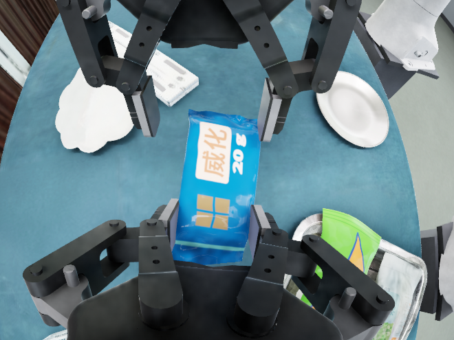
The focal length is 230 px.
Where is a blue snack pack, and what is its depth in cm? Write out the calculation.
Location: (208, 207)
Opposite edges: (181, 185), (255, 193)
Apparent size = √((255 − 181)² + (193 − 185)²) = 74 px
Actual size ≈ 5.0 cm
Depth = focal length × actual size / apparent size = 230 × 5.0 / 74 = 15.5 cm
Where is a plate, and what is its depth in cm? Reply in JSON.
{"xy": [353, 118], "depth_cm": 29.0}
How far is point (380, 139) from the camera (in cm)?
26.9
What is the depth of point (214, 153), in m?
0.153
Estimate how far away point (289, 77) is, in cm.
10.2
